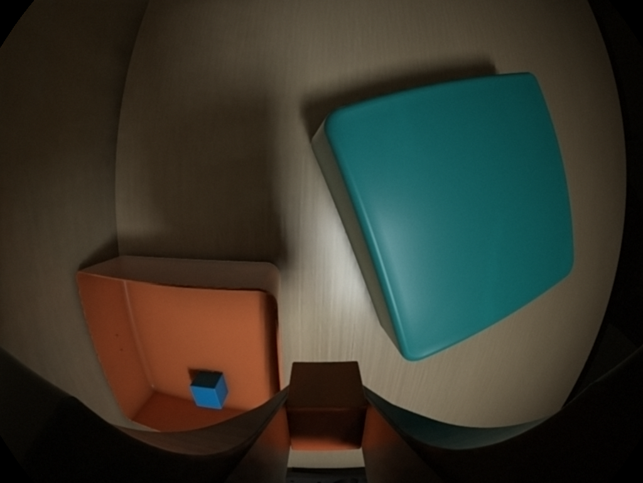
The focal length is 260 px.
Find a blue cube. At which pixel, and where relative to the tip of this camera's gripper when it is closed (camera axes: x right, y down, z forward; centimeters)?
[204, 394], offset (-12.0, 8.6, 10.6)

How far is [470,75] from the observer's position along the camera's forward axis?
0.19 meters

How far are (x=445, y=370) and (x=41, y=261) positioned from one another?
1.342 feet

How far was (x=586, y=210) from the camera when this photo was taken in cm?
21.6

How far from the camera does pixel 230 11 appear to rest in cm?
17.6

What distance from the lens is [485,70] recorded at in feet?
0.62

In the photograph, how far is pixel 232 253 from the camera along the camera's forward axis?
8.71 inches

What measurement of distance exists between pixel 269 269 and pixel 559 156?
258 millimetres

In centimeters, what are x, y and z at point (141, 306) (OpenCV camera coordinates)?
(-19.6, 7.1, 22.8)

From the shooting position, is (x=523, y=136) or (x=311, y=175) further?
(x=311, y=175)

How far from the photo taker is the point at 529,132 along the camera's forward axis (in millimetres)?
136

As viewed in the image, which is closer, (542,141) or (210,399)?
(542,141)

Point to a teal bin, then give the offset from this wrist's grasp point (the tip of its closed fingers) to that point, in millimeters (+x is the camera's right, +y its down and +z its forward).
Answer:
(466, 207), offset (92, -92, 39)

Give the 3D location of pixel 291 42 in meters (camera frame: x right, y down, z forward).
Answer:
(-0.027, -0.181, 0.186)

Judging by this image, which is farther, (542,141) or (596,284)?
(596,284)

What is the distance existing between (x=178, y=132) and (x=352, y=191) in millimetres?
176

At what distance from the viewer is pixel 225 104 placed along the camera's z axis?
196 millimetres

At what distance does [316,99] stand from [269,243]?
0.13 meters

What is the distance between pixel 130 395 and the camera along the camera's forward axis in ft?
0.67
